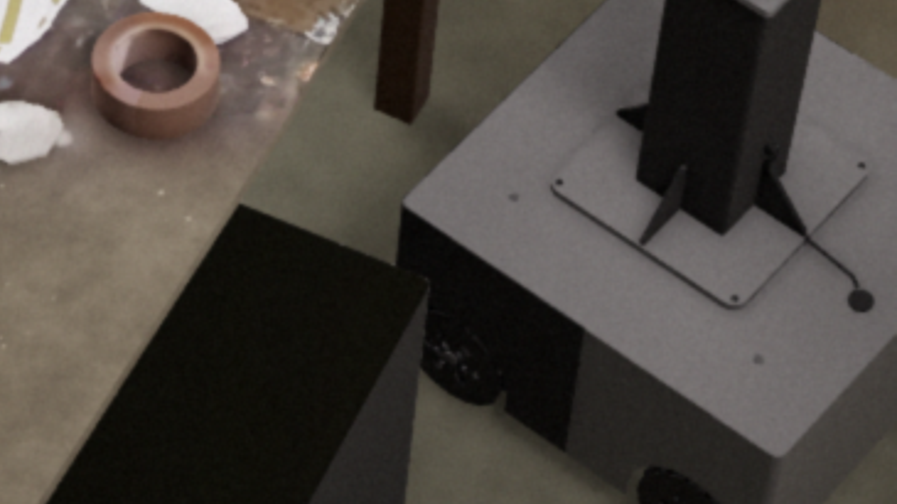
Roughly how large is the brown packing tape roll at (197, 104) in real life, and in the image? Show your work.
Actual span ~ 12.6 cm
Edges: (154, 12), (154, 140)
Span in the image = 140 - 12 = 128 px
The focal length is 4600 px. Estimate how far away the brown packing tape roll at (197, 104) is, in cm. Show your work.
Depth = focal length * actual span / span in the image = 4600 * 12.6 / 128 = 452.8 cm
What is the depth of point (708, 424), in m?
4.826
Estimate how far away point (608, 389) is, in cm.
492.1
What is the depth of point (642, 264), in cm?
493.0
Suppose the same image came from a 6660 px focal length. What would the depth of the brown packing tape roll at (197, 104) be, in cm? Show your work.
Depth = focal length * actual span / span in the image = 6660 * 12.6 / 128 = 655.6 cm
